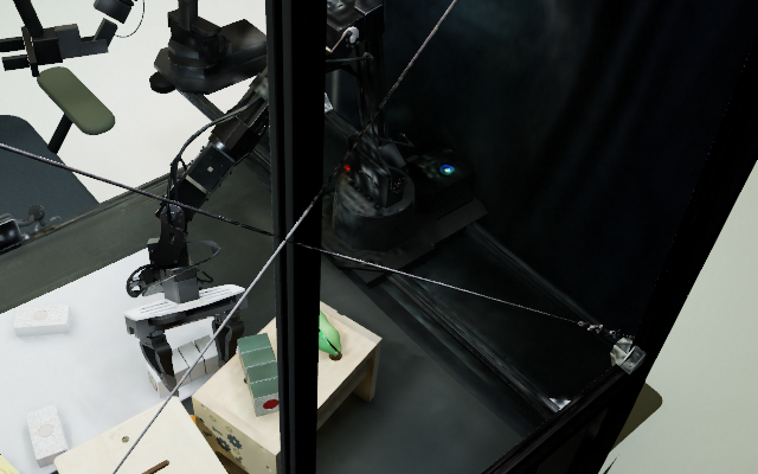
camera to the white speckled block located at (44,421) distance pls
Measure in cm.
roughly 104.4 centimetres
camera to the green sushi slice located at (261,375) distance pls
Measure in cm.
roughly 95.2 centimetres
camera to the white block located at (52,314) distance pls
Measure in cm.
roughly 116.1 centimetres
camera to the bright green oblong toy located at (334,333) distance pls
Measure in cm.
roughly 101.3 centimetres
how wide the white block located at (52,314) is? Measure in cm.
roughly 4.2 centimetres
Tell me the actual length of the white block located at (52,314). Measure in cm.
roughly 7.3 centimetres
